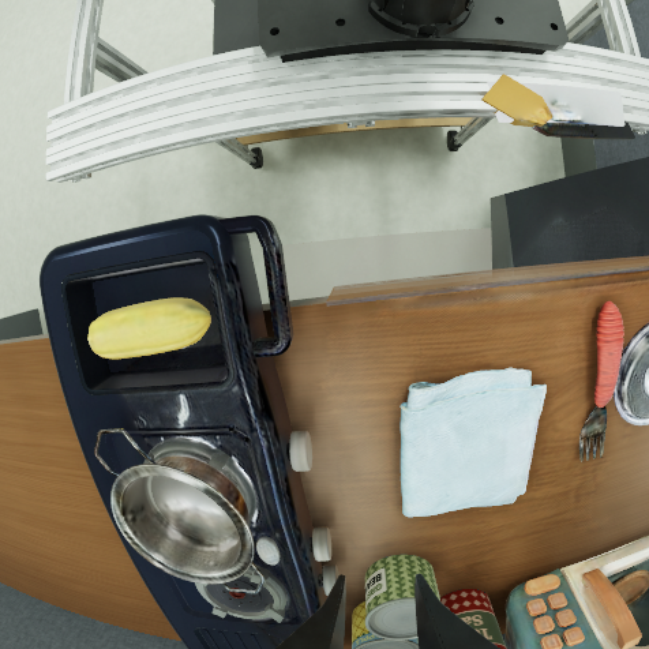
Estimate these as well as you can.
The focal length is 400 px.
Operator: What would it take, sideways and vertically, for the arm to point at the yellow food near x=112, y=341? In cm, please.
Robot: 16.2 cm to the left / 11.6 cm up
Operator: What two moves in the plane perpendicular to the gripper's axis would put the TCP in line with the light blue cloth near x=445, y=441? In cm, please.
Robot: 4.8 cm to the right / 5.2 cm up
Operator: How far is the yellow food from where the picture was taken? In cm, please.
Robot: 20.6 cm
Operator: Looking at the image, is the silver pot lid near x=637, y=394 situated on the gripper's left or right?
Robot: right
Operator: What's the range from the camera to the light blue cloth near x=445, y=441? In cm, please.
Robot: 26.2 cm
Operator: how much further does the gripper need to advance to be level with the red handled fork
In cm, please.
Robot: 8.8 cm
